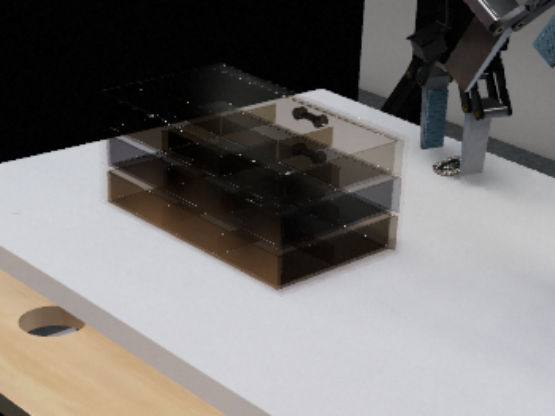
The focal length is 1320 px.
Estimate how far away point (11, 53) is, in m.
2.169
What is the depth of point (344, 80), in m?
2.770
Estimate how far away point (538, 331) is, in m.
0.995
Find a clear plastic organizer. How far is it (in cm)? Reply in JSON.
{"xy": [267, 164], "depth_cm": 97.9}
